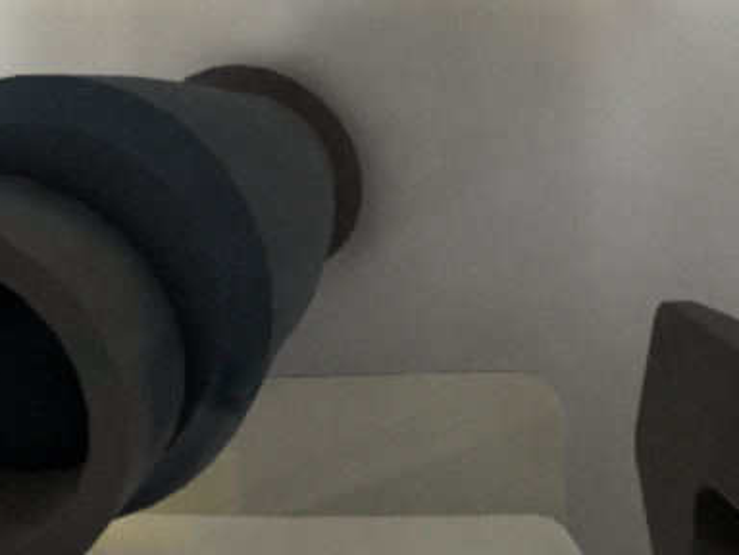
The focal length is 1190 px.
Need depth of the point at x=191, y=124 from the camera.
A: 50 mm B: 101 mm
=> B
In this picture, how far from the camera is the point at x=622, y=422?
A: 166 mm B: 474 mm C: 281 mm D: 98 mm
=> C
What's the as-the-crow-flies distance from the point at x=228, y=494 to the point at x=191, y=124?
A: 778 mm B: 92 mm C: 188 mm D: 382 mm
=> C
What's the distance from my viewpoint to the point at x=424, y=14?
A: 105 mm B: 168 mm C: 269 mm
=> C
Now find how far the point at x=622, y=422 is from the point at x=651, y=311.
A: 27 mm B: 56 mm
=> A
